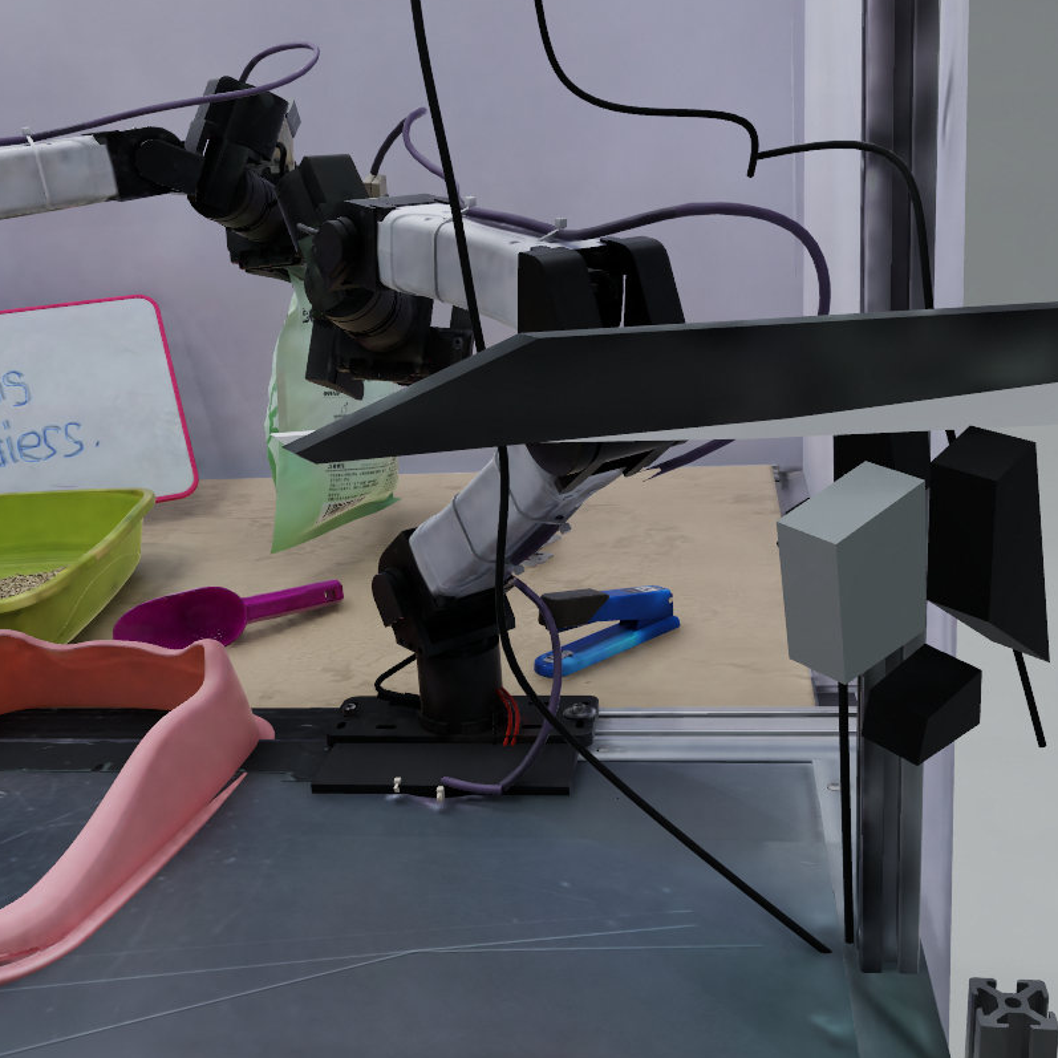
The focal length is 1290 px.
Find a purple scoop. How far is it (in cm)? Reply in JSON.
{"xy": [155, 620], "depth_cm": 116.1}
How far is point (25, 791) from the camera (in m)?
0.922
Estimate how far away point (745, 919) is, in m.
0.728
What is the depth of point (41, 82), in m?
1.671
